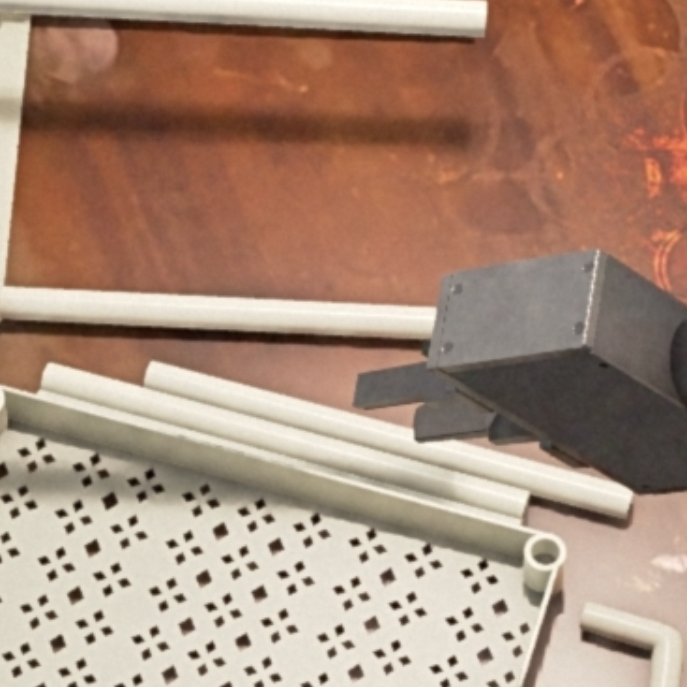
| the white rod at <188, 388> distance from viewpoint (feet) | 6.9 |
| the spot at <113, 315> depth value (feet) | 7.0 |
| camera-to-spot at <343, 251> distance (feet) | 7.1 |
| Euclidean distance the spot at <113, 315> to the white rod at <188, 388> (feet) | 0.2 |
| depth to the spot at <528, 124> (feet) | 7.2 |
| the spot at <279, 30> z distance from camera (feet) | 7.3 |
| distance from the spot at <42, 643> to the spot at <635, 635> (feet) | 0.9 |
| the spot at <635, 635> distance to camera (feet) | 6.7 |
